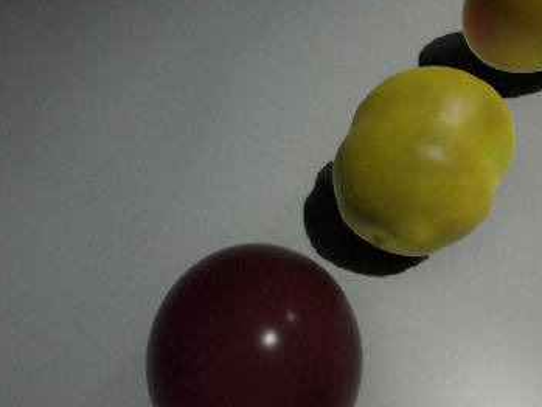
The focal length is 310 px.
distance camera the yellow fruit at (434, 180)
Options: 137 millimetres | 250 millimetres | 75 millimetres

75 millimetres

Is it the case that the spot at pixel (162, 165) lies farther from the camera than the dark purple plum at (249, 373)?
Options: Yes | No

Yes

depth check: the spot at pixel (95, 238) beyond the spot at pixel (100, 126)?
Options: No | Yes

No

